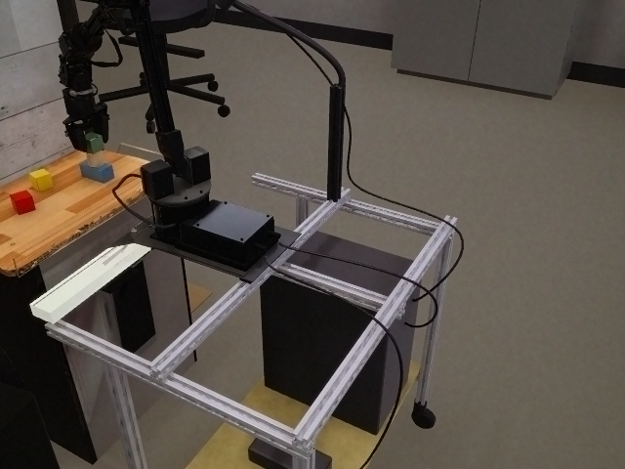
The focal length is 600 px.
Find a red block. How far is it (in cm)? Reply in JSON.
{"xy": [24, 197], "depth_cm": 104.6}
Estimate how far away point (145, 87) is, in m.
2.845
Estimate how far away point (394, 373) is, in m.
1.086
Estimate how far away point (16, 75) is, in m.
1.103
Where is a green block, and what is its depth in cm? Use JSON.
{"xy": [94, 148], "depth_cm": 112.5}
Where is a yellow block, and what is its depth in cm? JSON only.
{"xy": [43, 184], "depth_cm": 112.2}
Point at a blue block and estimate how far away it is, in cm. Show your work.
Position in the image: (101, 177)
Opposite edges: (80, 169), (114, 174)
Apparent size = sqrt((114 - 80)^2 + (174 - 169)^2) = 34 px
True size: about 6.8 cm
Depth = focal length * true size / apparent size = 600 * 6.8 / 34 = 120.0 cm
